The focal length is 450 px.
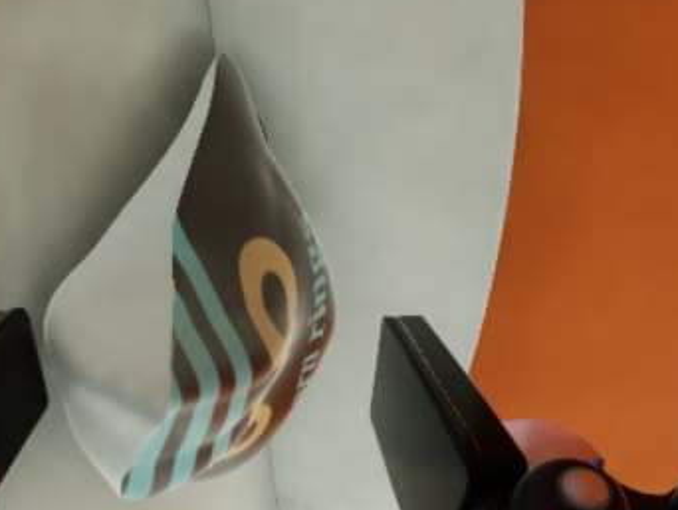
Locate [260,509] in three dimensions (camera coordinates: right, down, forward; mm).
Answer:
(-48, 172, 267)

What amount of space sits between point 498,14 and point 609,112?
5.5cm

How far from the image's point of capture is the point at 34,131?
8.0 centimetres

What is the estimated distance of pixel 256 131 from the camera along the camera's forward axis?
0.12 metres

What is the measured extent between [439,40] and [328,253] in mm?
90

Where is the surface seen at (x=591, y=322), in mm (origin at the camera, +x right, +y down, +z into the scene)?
(114, 27, 178)

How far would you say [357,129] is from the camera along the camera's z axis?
0.15 meters

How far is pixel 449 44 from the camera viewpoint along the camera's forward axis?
127 millimetres

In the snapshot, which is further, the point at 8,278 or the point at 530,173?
the point at 530,173

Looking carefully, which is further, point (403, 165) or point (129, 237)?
point (403, 165)

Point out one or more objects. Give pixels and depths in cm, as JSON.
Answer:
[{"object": "snack bag", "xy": [199, 382], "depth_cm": 5.3}]

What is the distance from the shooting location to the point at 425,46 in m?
0.13

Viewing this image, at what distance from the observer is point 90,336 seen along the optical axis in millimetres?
59

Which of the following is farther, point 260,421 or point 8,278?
point 260,421

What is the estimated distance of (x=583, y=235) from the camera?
161 mm

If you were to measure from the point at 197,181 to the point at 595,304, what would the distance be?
0.548 feet

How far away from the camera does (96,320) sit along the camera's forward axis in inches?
2.50

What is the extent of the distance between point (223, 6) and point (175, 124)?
0.05 m
